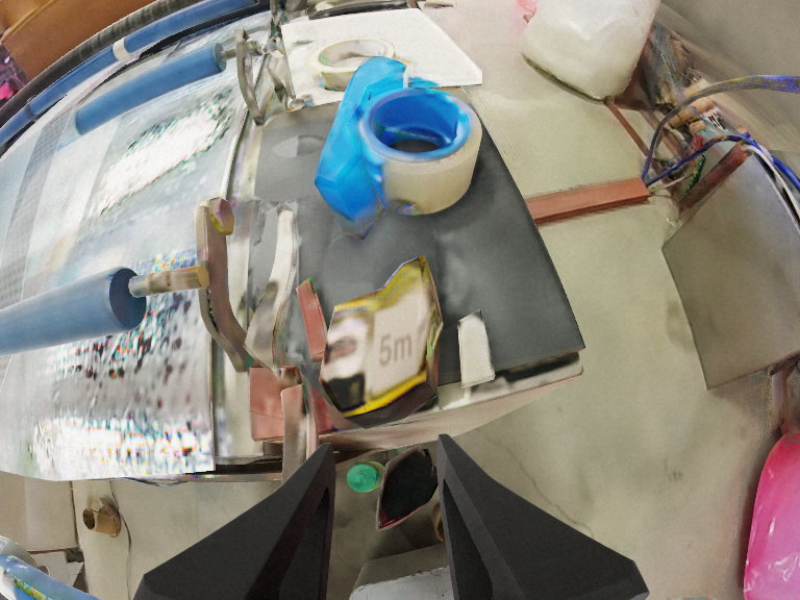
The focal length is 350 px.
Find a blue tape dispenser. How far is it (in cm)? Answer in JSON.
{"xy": [346, 167], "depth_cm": 21.6}
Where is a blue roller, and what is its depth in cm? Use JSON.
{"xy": [83, 316], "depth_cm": 13.1}
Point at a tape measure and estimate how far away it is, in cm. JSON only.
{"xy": [400, 343], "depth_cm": 18.3}
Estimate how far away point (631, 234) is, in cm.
116.4
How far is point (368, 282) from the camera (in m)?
0.240
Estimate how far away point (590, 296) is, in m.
1.064
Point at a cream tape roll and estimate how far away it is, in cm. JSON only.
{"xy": [360, 44], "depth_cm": 34.0}
